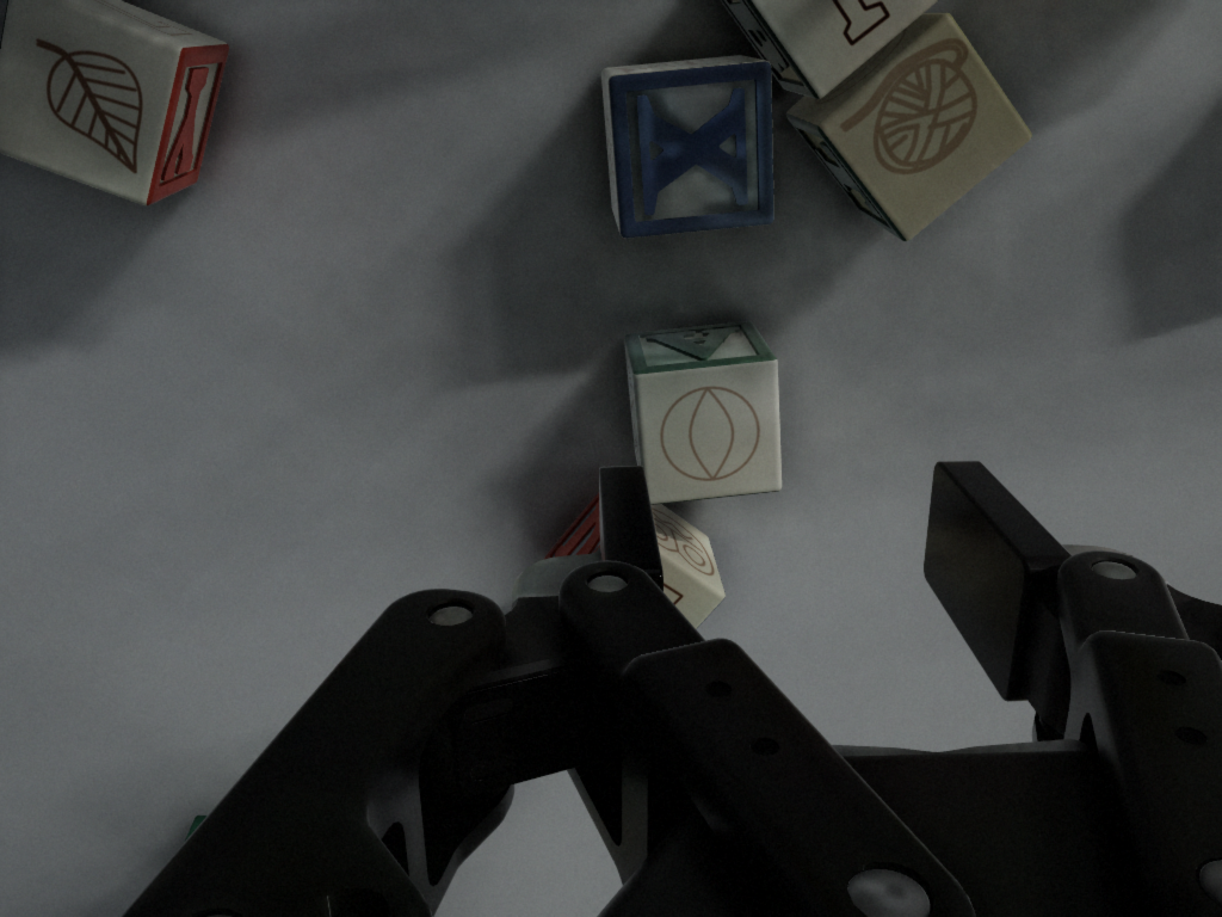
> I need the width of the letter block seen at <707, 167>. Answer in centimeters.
3 cm
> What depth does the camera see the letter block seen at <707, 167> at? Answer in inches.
8 in
